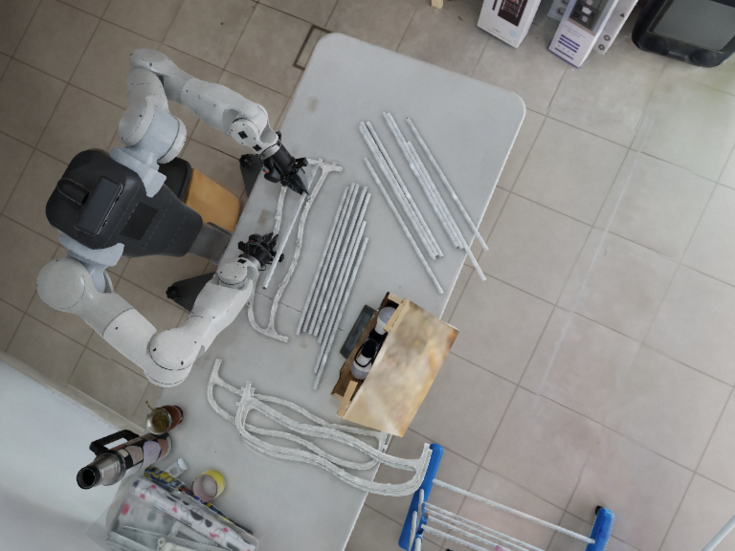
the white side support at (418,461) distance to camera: 1.44 m
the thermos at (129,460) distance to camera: 1.36 m
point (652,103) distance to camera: 2.18 m
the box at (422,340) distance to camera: 1.30 m
